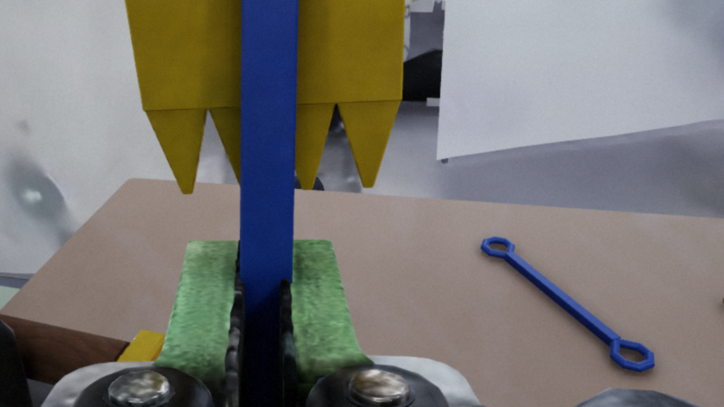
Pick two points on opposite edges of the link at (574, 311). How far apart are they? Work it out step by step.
Real size ~ 14.3 cm
Opposite edges: (483, 240), (649, 369)
Apparent size = sqrt((649 - 483)**2 + (369 - 240)**2) = 210 px
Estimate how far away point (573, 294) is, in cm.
46.2
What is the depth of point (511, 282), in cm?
47.6
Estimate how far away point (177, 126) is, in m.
0.10
